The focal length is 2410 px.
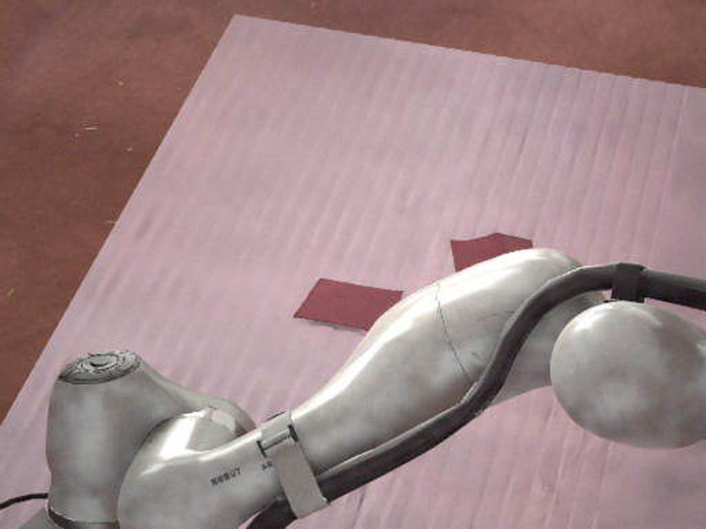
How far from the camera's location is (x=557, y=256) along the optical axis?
6.216 ft

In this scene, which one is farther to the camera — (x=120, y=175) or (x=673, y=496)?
(x=120, y=175)

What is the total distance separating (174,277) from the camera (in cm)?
280.5

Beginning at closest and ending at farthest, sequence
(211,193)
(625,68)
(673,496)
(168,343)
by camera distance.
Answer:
1. (673,496)
2. (168,343)
3. (211,193)
4. (625,68)

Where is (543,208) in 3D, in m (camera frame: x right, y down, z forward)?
(0.237, -0.069, 2.985)

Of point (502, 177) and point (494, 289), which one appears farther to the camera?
point (502, 177)

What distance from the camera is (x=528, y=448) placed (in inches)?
101.08

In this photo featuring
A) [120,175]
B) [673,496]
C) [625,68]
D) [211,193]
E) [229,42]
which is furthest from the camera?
[625,68]

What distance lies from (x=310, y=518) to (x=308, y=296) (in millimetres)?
403

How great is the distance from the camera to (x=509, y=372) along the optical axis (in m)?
1.89

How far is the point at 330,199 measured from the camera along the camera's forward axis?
9.757 ft

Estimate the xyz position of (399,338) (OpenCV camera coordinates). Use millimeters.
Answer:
(36, 58, 1903)

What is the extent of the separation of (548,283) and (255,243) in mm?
1055

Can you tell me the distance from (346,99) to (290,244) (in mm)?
368

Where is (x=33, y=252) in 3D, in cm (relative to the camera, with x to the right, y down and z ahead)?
(-45.2, -1.7, 341.3)

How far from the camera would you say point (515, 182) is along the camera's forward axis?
9.952ft

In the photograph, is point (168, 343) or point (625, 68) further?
point (625, 68)

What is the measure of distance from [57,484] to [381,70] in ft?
4.41

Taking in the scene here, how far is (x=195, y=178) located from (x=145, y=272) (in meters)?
0.22

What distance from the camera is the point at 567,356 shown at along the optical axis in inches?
70.60

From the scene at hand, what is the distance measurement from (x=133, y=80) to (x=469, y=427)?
1423 millimetres

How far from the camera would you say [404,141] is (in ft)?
10.18

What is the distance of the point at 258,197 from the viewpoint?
9.729 feet
